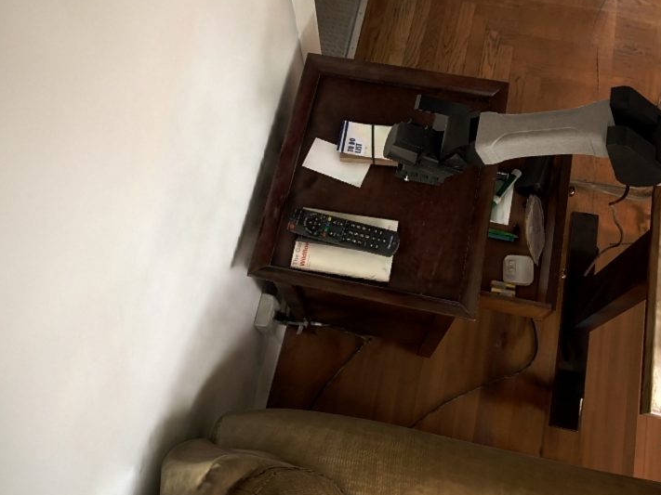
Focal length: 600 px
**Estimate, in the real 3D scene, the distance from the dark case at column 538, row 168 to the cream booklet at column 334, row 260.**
Approx. 0.49 metres

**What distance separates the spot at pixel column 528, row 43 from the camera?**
Approx. 2.04 metres

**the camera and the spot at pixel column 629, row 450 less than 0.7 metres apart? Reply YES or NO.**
NO

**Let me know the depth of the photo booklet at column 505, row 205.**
Approx. 1.27 metres

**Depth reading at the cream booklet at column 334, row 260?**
Approx. 1.13 metres

